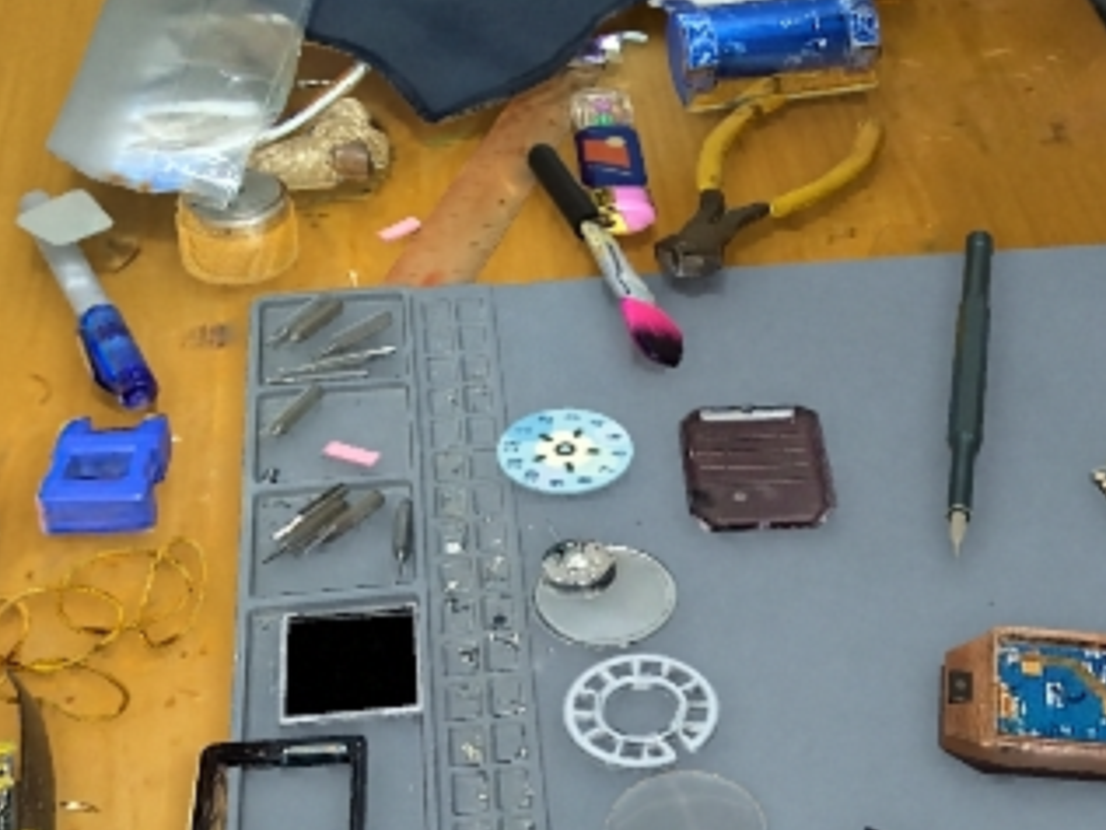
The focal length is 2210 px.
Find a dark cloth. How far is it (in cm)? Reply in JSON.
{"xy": [474, 36], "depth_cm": 75.9}
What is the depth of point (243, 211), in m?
0.662
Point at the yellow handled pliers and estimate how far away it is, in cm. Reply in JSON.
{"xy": [673, 253], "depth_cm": 67.4}
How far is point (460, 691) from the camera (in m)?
0.531
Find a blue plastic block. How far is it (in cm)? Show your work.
Position in the image: (117, 481)
Edge pixels: (49, 472), (167, 472)
Apparent size = 167 - 49 = 118 px
Physical size ~ 3.0 cm
Distance from the camera = focal length * physical size / apparent size = 2210 * 3.0 / 118 = 56.2 cm
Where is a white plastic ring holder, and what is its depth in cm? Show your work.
Position in the image: (568, 726)
Edge pixels: (564, 712), (717, 712)
Apparent size = 717 - 564 = 153 px
Physical size ~ 3.6 cm
Distance from the camera = focal length * physical size / apparent size = 2210 * 3.6 / 153 = 52.0 cm
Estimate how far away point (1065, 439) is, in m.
0.623
